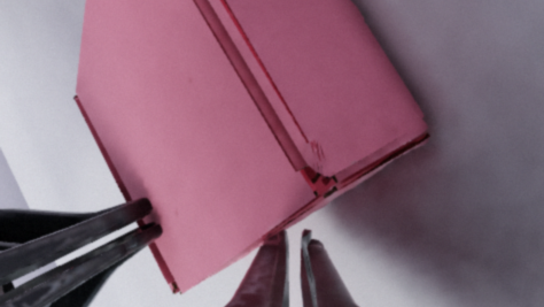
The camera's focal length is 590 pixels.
left or right from the fingertips to the pink box at x=203, y=83 ... left
end effector to point x=49, y=129 axial ... 8 in
camera depth of the pink box at x=203, y=83 ... 5 in
